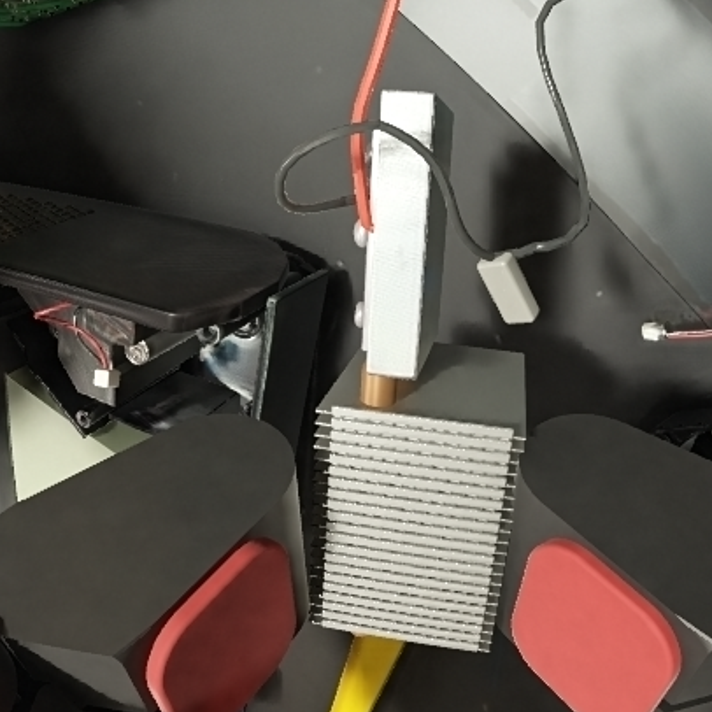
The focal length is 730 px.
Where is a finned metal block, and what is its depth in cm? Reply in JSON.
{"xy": [393, 411], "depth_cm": 11.7}
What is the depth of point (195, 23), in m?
0.195
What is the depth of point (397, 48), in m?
0.180
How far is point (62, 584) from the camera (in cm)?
9.3
